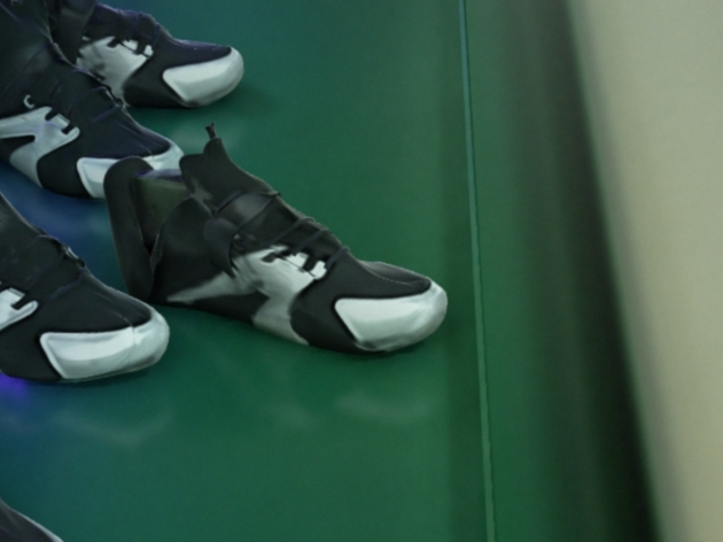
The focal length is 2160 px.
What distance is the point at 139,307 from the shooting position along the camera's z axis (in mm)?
1386

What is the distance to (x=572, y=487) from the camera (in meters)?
1.214

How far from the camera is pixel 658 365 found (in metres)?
1.332

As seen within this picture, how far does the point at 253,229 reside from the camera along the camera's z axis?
1.417m

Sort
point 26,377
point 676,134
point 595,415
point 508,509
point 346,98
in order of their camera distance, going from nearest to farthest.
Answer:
point 508,509
point 595,415
point 26,377
point 676,134
point 346,98

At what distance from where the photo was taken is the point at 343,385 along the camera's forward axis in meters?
1.387

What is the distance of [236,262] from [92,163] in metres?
0.234

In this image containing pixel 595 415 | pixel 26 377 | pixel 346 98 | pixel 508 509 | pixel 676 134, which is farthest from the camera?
pixel 346 98

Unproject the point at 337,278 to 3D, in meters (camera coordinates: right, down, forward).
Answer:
(-0.015, 0.005, 1.405)

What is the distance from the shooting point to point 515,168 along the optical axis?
1.577 meters

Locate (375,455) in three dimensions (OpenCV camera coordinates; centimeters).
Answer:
(0.9, 11.2, 131.6)

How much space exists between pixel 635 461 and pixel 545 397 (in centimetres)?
8.2

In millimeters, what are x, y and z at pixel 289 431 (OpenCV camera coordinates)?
(-44, 99, 1339)

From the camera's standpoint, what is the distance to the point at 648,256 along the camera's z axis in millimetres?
1458

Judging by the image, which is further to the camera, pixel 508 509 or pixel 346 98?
pixel 346 98

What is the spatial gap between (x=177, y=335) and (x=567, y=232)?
278mm

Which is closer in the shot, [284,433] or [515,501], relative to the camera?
[515,501]

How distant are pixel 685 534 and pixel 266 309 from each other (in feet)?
1.205

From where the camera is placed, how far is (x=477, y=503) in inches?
50.09

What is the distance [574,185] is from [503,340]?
0.231 m

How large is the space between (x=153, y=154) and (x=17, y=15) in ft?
0.539

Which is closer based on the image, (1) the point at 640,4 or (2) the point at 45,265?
(2) the point at 45,265

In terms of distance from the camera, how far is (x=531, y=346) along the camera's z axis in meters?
1.351
